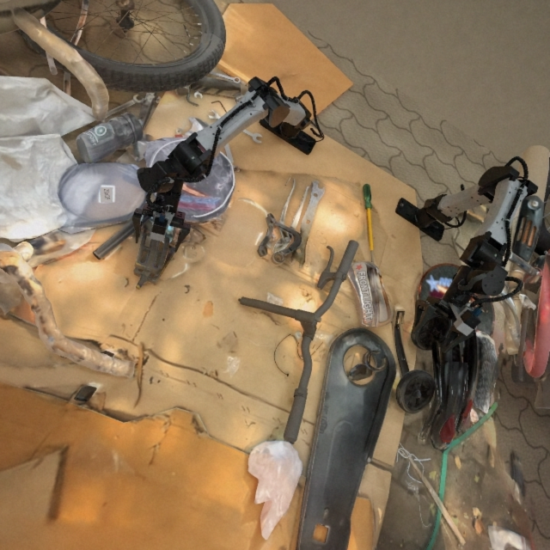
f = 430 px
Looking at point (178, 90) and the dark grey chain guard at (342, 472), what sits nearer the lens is the dark grey chain guard at (342, 472).
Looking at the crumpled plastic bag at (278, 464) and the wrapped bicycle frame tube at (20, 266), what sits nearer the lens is the wrapped bicycle frame tube.
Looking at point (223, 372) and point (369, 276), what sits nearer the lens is point (223, 372).
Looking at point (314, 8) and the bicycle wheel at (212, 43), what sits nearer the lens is the bicycle wheel at (212, 43).
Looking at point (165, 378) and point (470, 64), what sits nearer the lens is point (165, 378).
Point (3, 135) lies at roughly 39 inches from the camera.
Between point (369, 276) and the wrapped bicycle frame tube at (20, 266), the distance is 37 inches.
